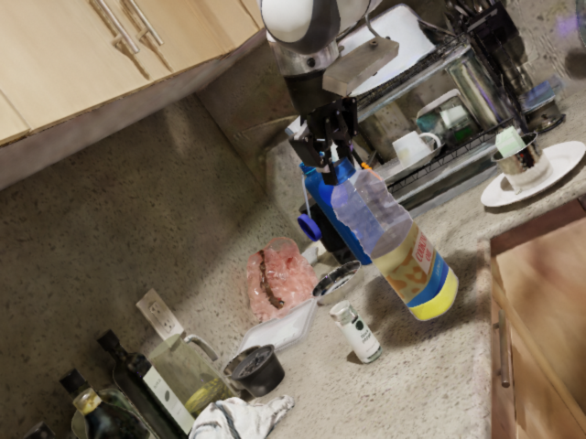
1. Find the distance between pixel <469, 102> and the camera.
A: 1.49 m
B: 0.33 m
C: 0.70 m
A: 1.49 m
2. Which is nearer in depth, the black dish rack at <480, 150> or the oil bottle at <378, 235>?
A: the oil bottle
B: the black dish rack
A: the oil bottle
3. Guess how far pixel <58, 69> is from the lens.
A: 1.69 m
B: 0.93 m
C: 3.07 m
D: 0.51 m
B: 0.93 m
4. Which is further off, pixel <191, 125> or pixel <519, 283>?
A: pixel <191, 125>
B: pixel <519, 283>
A: pixel <191, 125>
